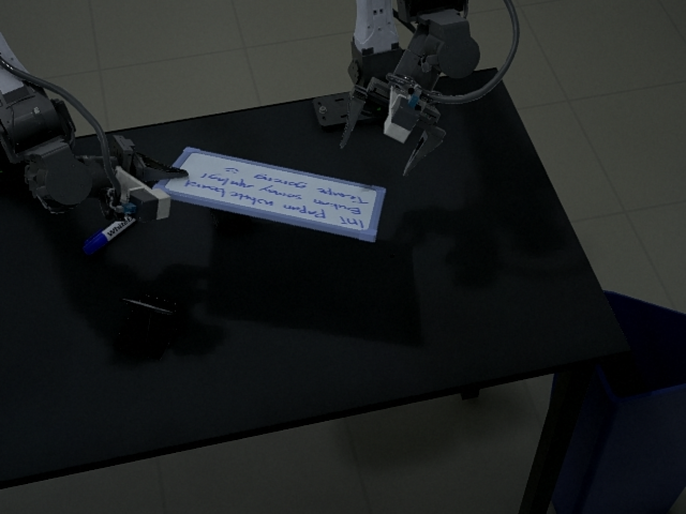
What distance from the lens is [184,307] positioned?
1670 mm

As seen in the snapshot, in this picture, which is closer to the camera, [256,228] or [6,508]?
[256,228]

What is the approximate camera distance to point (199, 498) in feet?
7.51

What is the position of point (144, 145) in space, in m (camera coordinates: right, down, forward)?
(-0.329, -0.185, 1.874)

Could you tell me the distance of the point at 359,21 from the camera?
1772mm

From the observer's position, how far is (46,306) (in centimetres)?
167.0

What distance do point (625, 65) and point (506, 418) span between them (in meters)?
1.18

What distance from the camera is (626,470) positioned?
2017 millimetres

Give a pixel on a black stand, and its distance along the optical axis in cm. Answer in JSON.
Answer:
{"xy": [153, 329], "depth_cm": 164.1}

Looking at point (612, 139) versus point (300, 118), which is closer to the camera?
point (300, 118)

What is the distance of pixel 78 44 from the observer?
314.1cm

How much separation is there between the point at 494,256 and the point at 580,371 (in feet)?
0.70

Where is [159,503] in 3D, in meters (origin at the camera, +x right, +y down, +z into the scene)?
(-0.370, 0.498, 2.280)

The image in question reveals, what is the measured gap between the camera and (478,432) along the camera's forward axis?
2.38m

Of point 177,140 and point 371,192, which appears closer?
point 371,192

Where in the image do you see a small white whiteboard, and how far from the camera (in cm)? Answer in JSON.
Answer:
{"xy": [332, 197], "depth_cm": 157.5}

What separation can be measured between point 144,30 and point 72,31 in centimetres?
20.1

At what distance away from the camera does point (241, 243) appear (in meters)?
1.75

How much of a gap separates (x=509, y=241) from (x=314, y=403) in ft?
1.36
